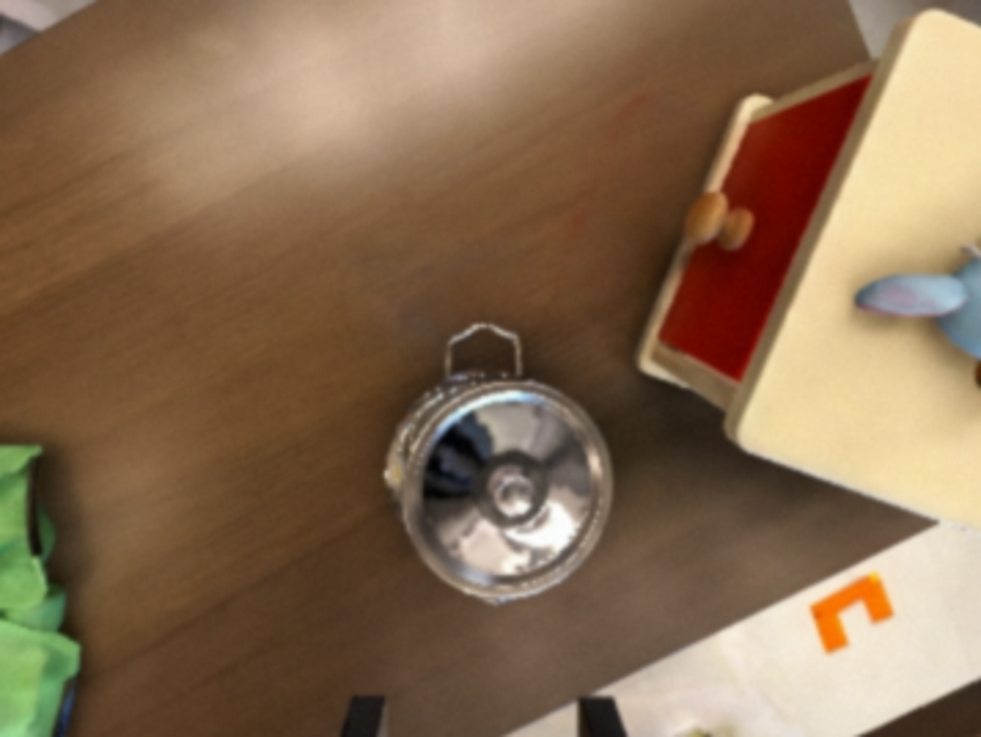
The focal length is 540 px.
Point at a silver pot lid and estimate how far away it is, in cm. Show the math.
Pixel: (495, 449)
Edge pixels: (506, 379), (506, 598)
Span in the image = 598 − 379 = 219 px
Real span ≈ 9.9 cm
Depth = focal length × real span ÷ span in the image = 540 × 9.9 ÷ 219 = 24.4 cm
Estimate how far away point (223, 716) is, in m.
0.309
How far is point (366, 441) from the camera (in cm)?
29.1
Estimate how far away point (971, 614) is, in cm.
110.3
